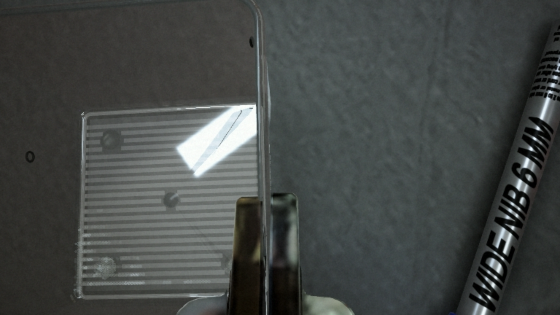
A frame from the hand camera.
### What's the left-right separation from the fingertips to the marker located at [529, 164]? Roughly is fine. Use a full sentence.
Centering the tool tip on the marker located at [529, 164] calls for a sideways translation of 9 cm right.

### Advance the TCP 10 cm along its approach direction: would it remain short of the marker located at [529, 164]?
Nope

